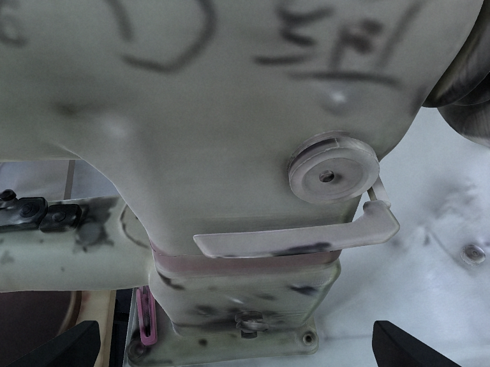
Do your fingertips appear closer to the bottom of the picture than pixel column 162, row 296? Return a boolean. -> true
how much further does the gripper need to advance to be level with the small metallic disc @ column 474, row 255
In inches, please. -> 12.1 inches
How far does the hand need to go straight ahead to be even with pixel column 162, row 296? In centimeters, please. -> 14.4 centimeters
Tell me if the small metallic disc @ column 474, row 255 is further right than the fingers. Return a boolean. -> true
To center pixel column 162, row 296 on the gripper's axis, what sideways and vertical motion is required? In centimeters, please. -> left: 6.2 centimeters and down: 7.4 centimeters
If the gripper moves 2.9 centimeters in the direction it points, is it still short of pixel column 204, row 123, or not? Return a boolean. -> true
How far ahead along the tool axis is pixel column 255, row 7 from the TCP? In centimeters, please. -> 2.9 centimeters
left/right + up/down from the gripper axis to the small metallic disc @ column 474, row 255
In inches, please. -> right: 11.7 inches and down: 4.6 inches
